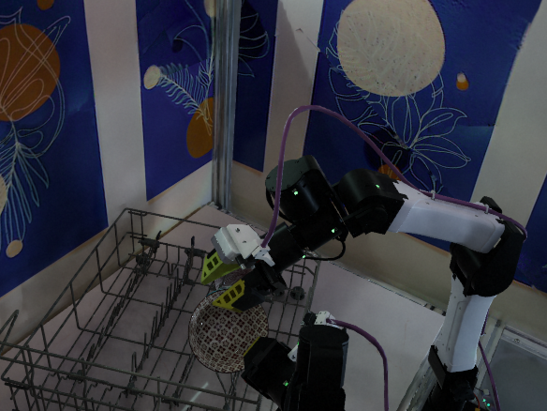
Does the grey wire dish rack seen at (x=130, y=387) lie beyond 2000 millimetres of the camera? (Y/N)
N

Based on this photo, what's the distance between the grey wire dish rack seen at (x=130, y=387) and the spot at pixel (x=308, y=223)?
About 526 millimetres

What is the distance between the camera and the spot at pixel (x=374, y=109)?
About 1270 millimetres

What's the camera depth reading for the spot at pixel (x=413, y=7)?
About 1119 millimetres

Checking: how far is the spot at pixel (x=385, y=331) from my camera right now?
About 1283 millimetres

Please estimate how far the spot at pixel (x=509, y=98) lies from the spot at pixel (x=364, y=403).
About 656 millimetres

Of the spot at pixel (x=308, y=223) and the spot at pixel (x=364, y=403), which lies nearer to the camera?
The spot at pixel (x=308, y=223)

